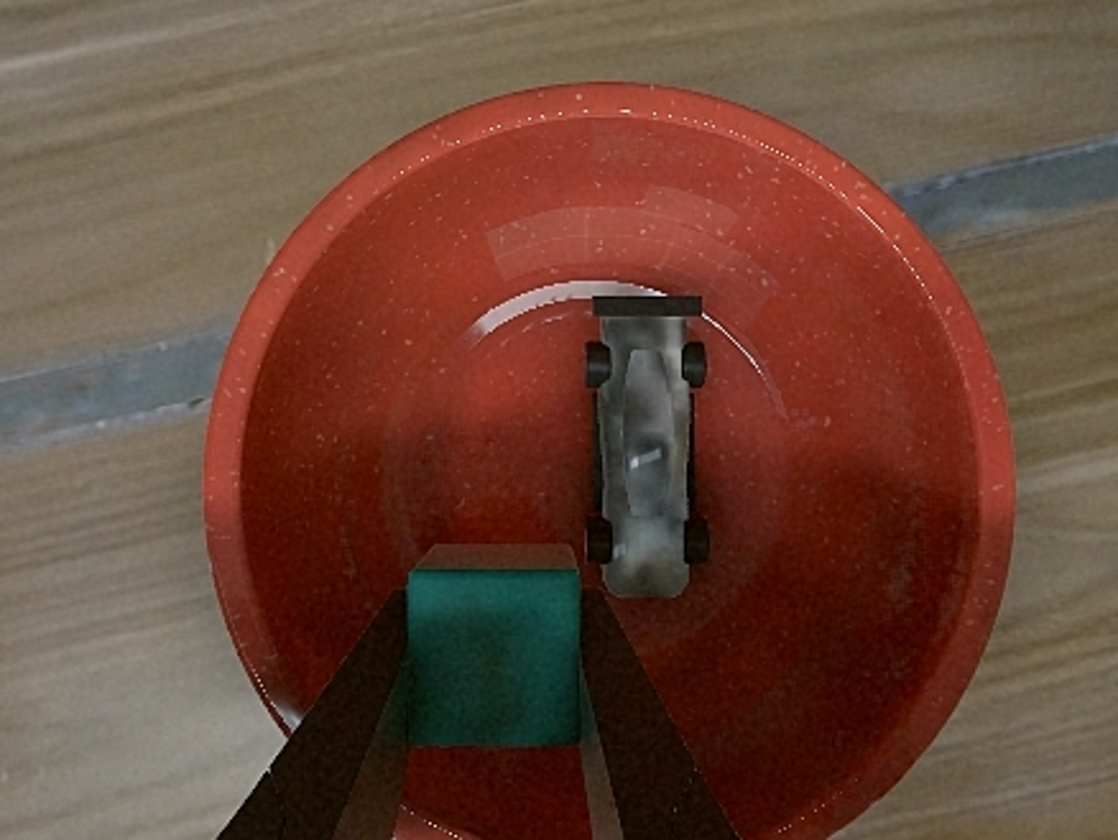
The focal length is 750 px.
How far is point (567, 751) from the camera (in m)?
0.18
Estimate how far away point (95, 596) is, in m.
0.20
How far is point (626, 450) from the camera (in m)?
0.19
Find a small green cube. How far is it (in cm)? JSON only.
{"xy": [524, 601], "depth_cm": 10.9}
